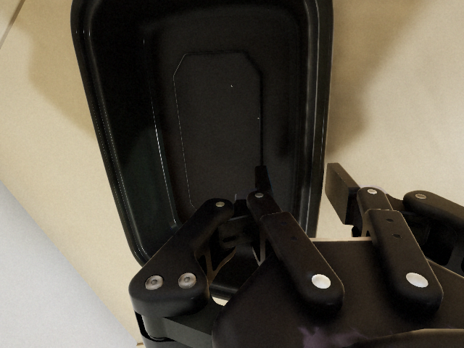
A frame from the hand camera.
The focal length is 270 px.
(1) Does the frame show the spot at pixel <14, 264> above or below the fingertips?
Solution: In the frame, the spot at pixel <14, 264> is below the fingertips.
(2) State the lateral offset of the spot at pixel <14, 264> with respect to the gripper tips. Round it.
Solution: For the spot at pixel <14, 264>: 30 centimeters left.
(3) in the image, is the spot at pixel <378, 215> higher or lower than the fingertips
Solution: The spot at pixel <378, 215> is lower in the image.
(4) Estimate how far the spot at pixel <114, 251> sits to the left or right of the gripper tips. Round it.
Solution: Estimate: 18 centimeters left.
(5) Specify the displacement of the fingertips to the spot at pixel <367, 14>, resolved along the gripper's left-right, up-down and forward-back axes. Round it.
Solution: Estimate: 3 centimeters right, 9 centimeters up and 1 centimeter forward.
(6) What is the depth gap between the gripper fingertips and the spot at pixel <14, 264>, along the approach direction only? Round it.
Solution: About 8 centimeters, forward only.
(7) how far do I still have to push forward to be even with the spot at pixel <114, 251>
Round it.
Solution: About 9 centimeters along the axis.
